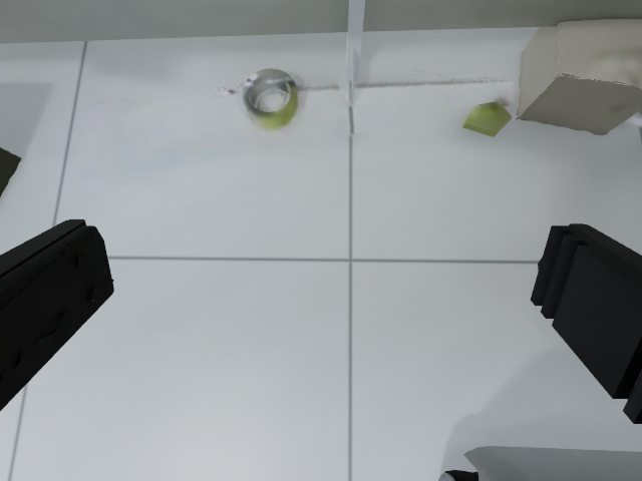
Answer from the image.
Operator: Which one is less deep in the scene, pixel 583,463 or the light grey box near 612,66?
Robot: Pixel 583,463.
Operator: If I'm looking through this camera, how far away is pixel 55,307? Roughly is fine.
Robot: 6 centimeters.
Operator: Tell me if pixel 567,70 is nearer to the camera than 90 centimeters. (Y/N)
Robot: Y.
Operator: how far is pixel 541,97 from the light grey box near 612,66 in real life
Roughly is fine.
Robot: 11 centimeters.
